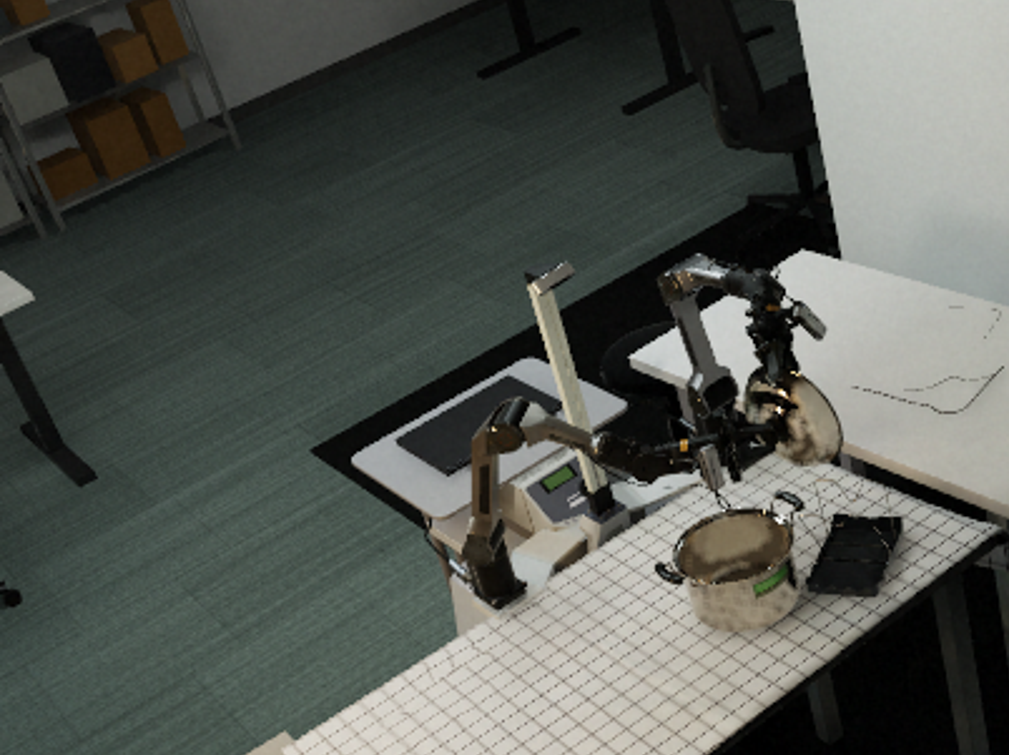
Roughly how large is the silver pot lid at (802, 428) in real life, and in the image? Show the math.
Real span ≈ 20.8 cm
Edge pixels: (750, 376), (833, 458)
Span in the image = √((833 − 750)² + (458 − 376)²) = 117 px
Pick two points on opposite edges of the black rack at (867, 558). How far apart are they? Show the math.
Real span ≈ 15.1 cm
Edge pixels: (818, 553), (895, 558)
Span in the image = √((895 − 818)² + (558 − 553)²) = 77 px
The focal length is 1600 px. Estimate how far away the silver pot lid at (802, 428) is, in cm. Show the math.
Depth = focal length × real span / span in the image = 1600 × 20.8 / 117 = 284.4 cm
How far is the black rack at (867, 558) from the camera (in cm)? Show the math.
Depth = focal length × real span / span in the image = 1600 × 15.1 / 77 = 313.8 cm
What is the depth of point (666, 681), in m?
2.83
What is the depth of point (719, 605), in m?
2.86
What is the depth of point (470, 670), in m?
2.98
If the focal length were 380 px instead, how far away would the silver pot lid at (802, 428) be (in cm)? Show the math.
Depth = focal length × real span / span in the image = 380 × 20.8 / 117 = 67.6 cm
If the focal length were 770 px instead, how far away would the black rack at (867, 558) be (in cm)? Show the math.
Depth = focal length × real span / span in the image = 770 × 15.1 / 77 = 151.0 cm
